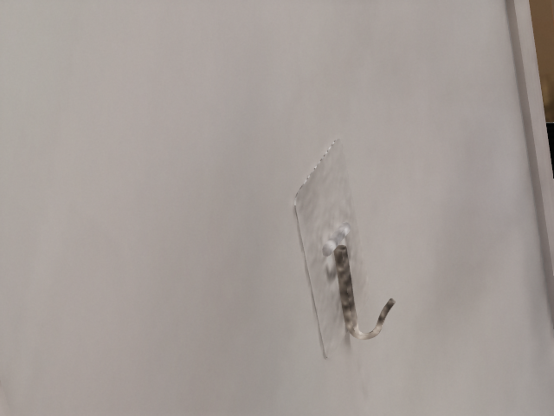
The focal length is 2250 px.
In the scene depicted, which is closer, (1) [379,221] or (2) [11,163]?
(2) [11,163]

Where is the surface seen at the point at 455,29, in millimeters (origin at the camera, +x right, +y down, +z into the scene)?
(61, -61, 769)

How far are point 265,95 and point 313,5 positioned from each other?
4.1 cm

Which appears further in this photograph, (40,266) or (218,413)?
(218,413)

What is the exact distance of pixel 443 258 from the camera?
77.2cm

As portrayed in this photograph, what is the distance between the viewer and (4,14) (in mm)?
503

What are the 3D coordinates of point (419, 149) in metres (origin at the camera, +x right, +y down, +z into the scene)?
(0.047, -0.019, 0.745)

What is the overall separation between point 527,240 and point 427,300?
4.21 inches

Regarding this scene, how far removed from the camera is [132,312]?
56.7cm

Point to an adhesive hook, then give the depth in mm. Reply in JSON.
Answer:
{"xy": [339, 229], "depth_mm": 682}

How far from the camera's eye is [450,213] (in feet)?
2.545

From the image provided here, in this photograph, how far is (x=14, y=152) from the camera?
0.510 m

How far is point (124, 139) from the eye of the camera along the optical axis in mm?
558

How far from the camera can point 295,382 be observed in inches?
26.11

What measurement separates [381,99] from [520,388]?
7.47 inches

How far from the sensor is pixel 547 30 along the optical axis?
1.719 meters

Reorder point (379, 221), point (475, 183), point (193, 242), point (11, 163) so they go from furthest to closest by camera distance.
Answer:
point (475, 183) → point (379, 221) → point (193, 242) → point (11, 163)

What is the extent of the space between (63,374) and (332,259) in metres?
0.161
